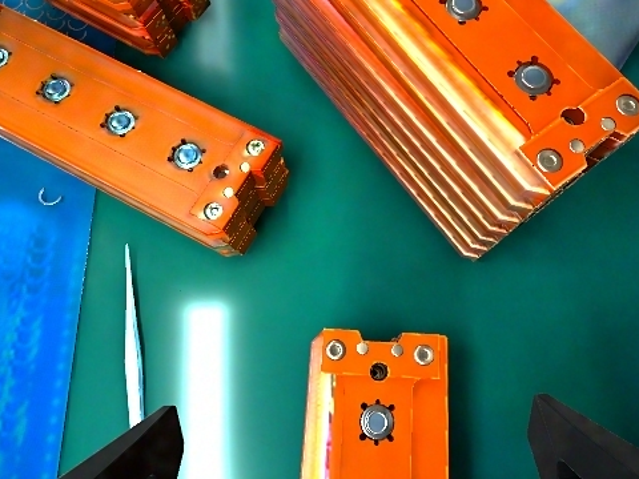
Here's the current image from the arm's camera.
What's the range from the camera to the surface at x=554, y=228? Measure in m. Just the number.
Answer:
0.241
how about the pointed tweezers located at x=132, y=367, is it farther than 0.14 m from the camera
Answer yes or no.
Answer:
yes
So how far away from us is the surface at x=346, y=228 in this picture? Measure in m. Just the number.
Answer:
0.250
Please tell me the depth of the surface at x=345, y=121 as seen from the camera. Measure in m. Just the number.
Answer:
0.270
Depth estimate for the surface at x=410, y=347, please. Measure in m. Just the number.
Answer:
0.183
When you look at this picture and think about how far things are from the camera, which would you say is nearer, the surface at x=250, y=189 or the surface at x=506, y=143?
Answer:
surface at x=506, y=143
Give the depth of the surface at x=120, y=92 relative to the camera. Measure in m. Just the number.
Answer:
0.230
